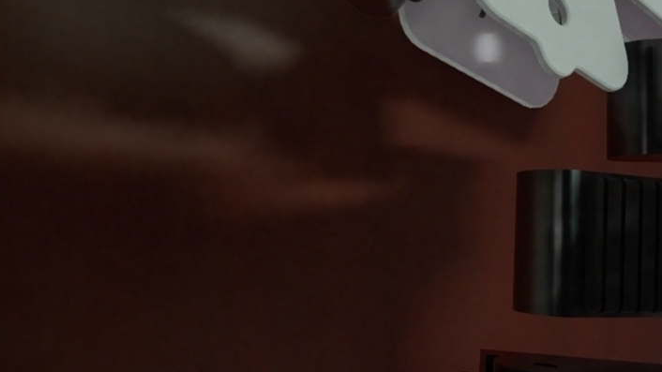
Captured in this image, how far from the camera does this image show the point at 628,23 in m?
0.137

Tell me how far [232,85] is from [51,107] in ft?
0.135

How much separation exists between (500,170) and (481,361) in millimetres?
121

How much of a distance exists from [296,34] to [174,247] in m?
0.064

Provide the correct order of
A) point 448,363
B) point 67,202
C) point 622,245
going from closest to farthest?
point 622,245 → point 67,202 → point 448,363

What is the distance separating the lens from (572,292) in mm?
86

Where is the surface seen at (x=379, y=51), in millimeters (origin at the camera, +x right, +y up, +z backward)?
(14, 38, -167)

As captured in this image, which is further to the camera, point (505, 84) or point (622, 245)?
point (505, 84)

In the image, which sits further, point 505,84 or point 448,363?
point 448,363

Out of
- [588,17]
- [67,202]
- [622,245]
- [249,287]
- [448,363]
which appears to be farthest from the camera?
[448,363]

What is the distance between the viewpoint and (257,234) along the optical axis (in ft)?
0.500

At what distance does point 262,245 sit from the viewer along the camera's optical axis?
0.153 meters

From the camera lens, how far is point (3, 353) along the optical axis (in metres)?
0.127

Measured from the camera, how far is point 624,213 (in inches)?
3.44

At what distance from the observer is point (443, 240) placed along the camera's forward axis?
0.181 meters

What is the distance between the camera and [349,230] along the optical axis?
0.541 ft

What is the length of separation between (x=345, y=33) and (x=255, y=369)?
95mm

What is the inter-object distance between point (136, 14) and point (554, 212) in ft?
0.336

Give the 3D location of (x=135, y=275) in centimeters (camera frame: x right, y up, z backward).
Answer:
(-4.6, -2.1, -13.9)

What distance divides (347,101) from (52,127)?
74mm

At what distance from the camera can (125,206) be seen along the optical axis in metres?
0.137

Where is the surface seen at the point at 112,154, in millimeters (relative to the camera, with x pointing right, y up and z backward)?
(-50, 7, -135)
